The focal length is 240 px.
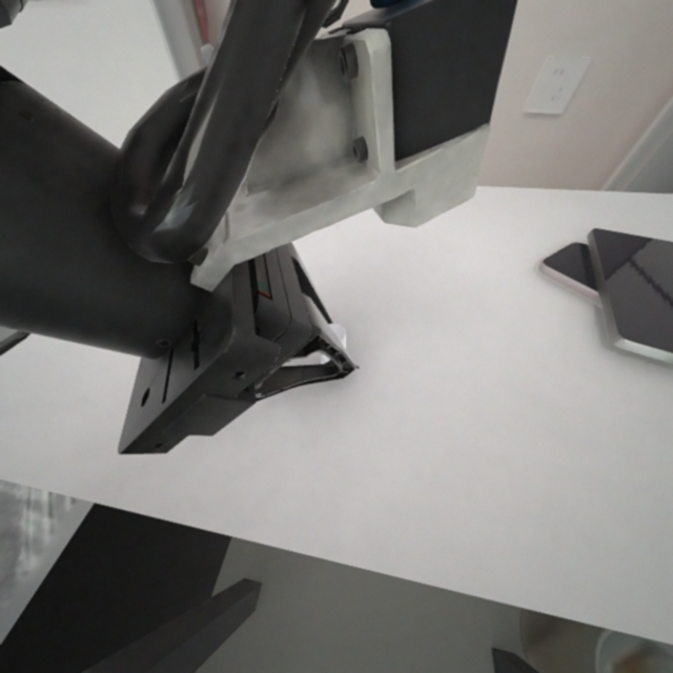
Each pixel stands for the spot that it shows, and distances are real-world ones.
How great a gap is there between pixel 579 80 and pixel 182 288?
881 millimetres

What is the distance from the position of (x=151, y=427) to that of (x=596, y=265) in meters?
0.34

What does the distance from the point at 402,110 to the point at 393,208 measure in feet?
0.08

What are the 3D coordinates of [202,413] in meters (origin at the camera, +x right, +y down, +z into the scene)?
(-0.036, 0.021, 0.064)

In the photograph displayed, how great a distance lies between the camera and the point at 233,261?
0.200 ft

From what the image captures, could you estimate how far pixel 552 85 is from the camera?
0.51 meters

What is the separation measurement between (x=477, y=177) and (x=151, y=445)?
0.13m

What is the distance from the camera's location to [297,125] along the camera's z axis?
6.1 cm

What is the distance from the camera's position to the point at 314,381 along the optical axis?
0.464ft

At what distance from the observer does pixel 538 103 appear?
1.740 ft

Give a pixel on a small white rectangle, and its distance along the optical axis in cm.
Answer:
(558, 94), 51.7 cm

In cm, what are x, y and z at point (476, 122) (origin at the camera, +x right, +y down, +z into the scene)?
(3.7, -5.6, 6.2)

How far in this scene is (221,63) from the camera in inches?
1.30

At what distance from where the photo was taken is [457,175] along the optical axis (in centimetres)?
7.0

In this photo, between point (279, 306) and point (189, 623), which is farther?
point (189, 623)

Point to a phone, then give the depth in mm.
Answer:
[577, 255], 236 mm

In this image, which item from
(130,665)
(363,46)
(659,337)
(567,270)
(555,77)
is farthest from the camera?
(555,77)

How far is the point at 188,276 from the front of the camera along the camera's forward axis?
0.07 metres

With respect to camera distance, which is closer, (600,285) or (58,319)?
(58,319)
